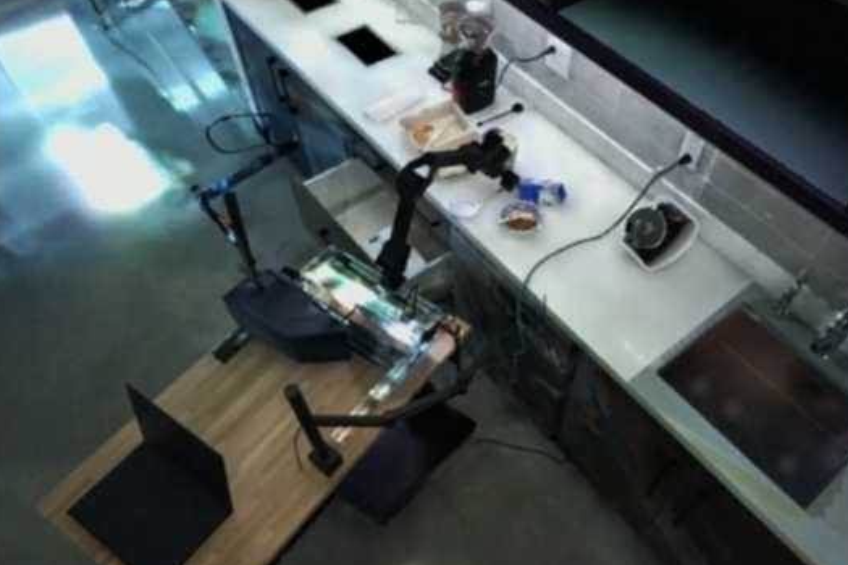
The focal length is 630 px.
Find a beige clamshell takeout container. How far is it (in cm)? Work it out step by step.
Location: (459, 133)
Opposite edges: (407, 135), (469, 120)
Size in pixels = sqrt((469 - 407)**2 + (135 - 120)**2) = 64 px
Physical size ~ 23.8 cm
Distance from the camera = focal length * physical size / size in pixels = 630 * 23.8 / 64 = 234.3 cm
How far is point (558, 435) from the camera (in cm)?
257.1
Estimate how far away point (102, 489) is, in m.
1.657
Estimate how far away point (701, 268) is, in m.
2.040
